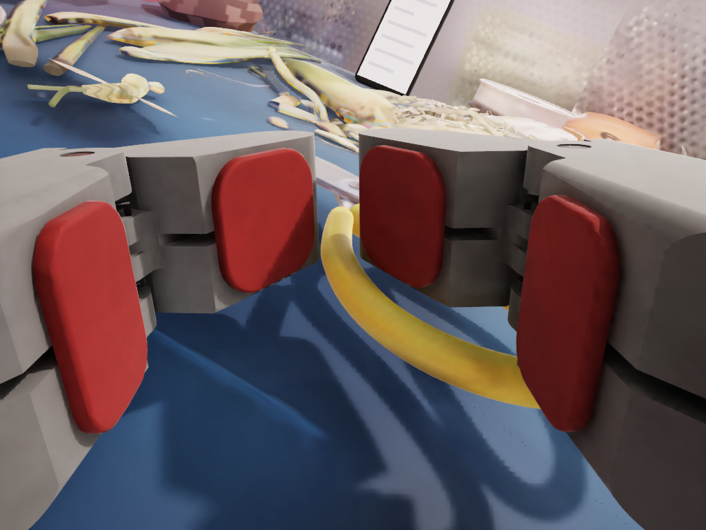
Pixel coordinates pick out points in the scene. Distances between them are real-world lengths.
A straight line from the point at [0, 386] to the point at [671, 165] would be 4 inches long.
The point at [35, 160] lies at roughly 3 inches from the camera.
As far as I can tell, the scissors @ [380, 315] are 4 inches from the camera.
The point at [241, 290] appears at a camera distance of 4 inches.
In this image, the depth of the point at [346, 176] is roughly 8 inches.
